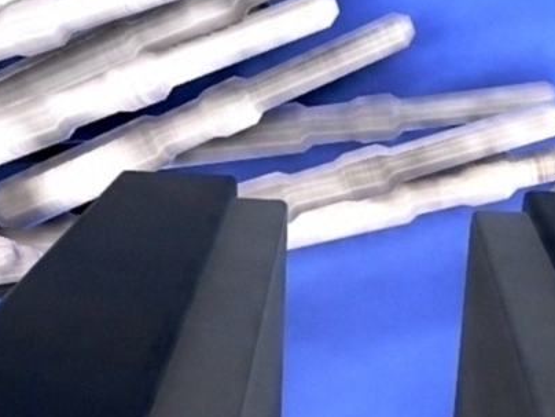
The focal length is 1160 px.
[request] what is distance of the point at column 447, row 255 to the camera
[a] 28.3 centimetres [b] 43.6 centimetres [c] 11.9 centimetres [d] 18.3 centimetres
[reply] c
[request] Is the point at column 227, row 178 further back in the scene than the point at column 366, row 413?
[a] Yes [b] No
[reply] b
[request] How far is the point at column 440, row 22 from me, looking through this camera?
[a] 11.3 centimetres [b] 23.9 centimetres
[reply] a
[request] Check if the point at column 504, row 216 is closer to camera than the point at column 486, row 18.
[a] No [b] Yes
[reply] b
